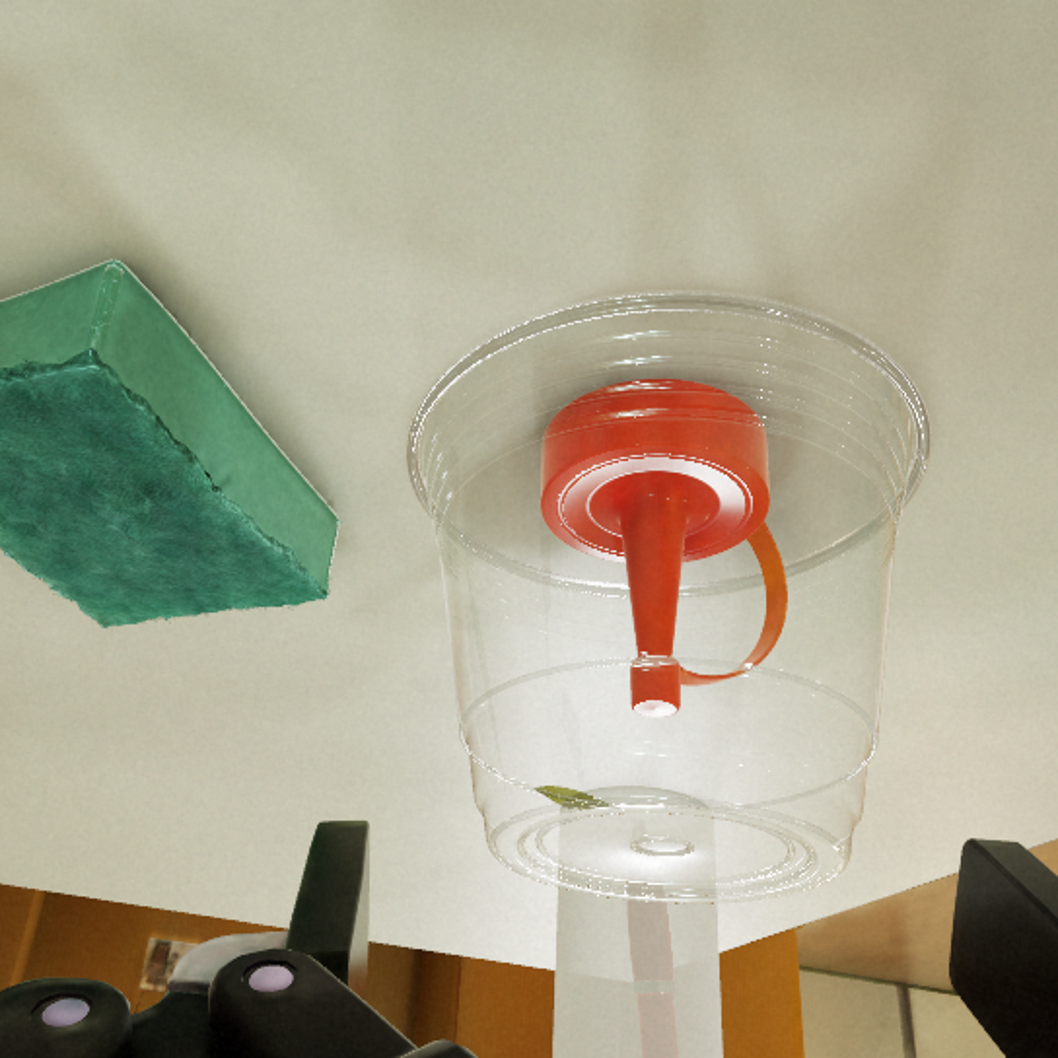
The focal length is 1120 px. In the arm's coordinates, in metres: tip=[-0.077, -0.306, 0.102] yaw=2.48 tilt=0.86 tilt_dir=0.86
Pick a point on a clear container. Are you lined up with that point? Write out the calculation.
Clear container: pixel (588, 494)
Where the gripper would land if it went straight down: (643, 820)
Error right in the picture ≈ -0.012 m
Error up in the picture ≈ 0.021 m
Picture right, in the arm's axes = (cos(yaw), sin(yaw)) = (cos(2.48), sin(2.48)) = (-0.789, 0.614)
Picture up, in the arm's axes = (-sin(yaw), cos(yaw)) = (-0.614, -0.789)
Move = error right · picture right + error up · picture up = -0.012 · (-0.789, 0.614) + 0.021 · (-0.614, -0.789) = (-0.003, -0.024) m
Goal = tip + move = (-0.077, -0.306) + (-0.003, -0.024) = (-0.080, -0.330) m
Length of the move = √((-0.003)² + (-0.024)²) = 0.024 m
Lined up (within 0.02 m)? 0.024 ≥ 0.02, so no
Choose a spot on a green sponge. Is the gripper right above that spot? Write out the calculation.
Green sponge: pixel (113, 493)
Where the gripper would land if it went straight down: (643, 820)
Error right in the picture ≈ -0.095 m
Error up in the picture ≈ -0.007 m, after correcting for the viewing angle (in raw pixels, the point is above the landing spot)
Picture right, in the arm's axes = (cos(yaw), sin(yaw)) = (cos(2.48), sin(2.48)) = (-0.789, 0.614)
Picture up, in the arm's axes = (-sin(yaw), cos(yaw)) = (-0.614, -0.789)
Move = error right · picture right + error up · picture up = -0.095 · (-0.789, 0.614) + (-0.007) · (-0.614, -0.789) = (0.079, -0.053) m
Goal = tip + move = (-0.077, -0.306) + (0.079, -0.053) = (0.002, -0.359) m
Length of the move = √(0.079² + (-0.053)²) = 0.095 m
Lined up (within 0.02 m)? 0.095 ≥ 0.02, so no
